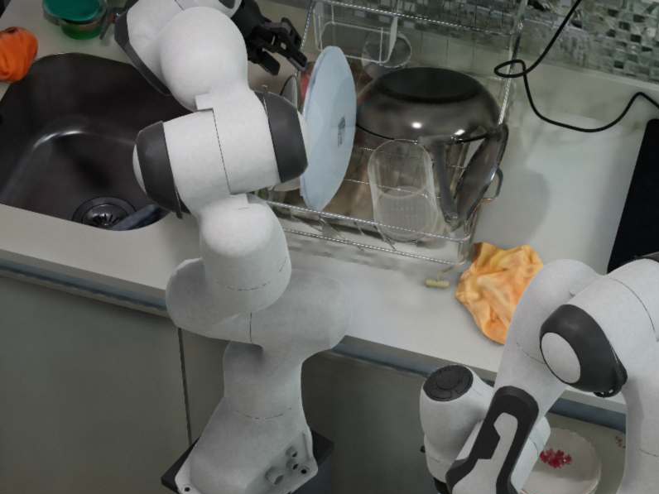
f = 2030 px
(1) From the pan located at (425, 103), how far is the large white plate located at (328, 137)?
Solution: 0.20 m.
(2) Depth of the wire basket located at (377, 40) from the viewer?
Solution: 3.26 m.
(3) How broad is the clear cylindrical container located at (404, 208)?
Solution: 0.10 m.
